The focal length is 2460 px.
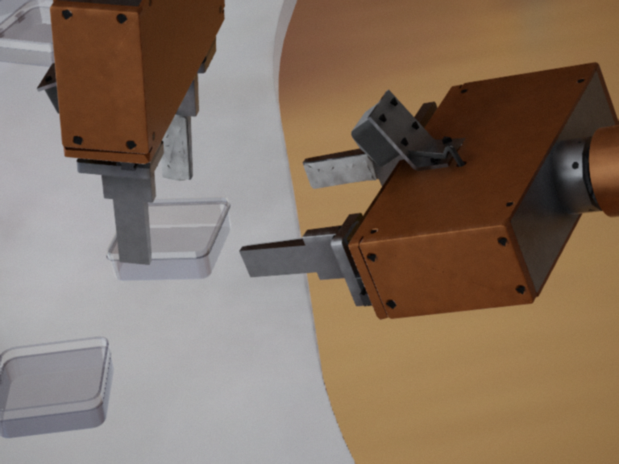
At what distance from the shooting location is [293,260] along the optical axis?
1217 mm

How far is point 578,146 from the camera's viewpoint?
1172 mm

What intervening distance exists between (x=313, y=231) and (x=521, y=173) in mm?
112

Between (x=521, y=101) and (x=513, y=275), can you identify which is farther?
(x=521, y=101)

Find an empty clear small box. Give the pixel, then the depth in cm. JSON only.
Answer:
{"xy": [38, 378], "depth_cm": 119.5}

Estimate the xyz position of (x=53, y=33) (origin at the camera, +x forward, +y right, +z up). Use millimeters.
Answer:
(1158, -120, 94)

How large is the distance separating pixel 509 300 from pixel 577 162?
0.077 m

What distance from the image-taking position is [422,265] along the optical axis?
115.0 centimetres

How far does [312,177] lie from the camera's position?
1296 mm

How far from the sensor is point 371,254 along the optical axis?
1.165m

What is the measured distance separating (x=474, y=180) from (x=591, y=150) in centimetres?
5.8

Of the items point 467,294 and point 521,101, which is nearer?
point 467,294

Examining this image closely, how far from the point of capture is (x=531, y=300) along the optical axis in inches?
44.77

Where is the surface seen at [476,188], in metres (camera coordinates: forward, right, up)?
(1.162, 0.079, 0.020)

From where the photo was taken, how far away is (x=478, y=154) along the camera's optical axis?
3.918 feet

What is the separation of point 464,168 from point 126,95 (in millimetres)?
166

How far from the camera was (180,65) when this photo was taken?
1229 millimetres
